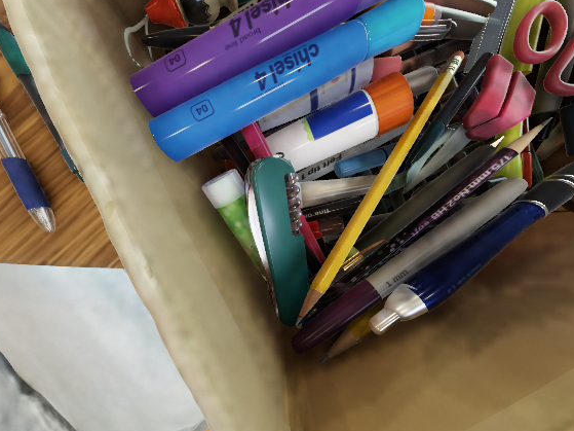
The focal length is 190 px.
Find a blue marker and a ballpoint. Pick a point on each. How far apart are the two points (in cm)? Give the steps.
Blue marker: pixel (302, 63), depth ≈ 7.3 cm
Ballpoint: pixel (535, 203), depth ≈ 8.3 cm
Gap across the image ≈ 11.5 cm
Depth gap = 8.3 − 7.3 = 1.0 cm
Distance = √(gap across the image² + depth gap²) = √(11.5² + 1.0²) = 11.5 cm
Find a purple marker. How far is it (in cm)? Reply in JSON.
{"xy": [229, 56], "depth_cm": 7.1}
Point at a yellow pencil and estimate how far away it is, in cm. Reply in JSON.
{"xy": [359, 222], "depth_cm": 8.3}
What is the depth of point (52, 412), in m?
0.429
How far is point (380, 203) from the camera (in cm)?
12.3
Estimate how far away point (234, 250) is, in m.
0.102
